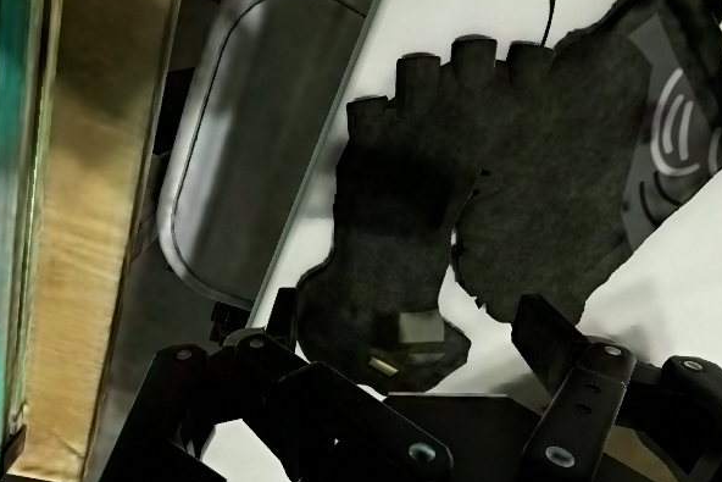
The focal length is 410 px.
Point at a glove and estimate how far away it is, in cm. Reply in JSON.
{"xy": [616, 164], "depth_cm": 20.9}
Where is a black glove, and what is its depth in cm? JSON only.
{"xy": [423, 129], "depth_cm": 19.6}
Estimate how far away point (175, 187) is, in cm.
45.7
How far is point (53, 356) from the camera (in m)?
0.416
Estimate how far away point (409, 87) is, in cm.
19.1
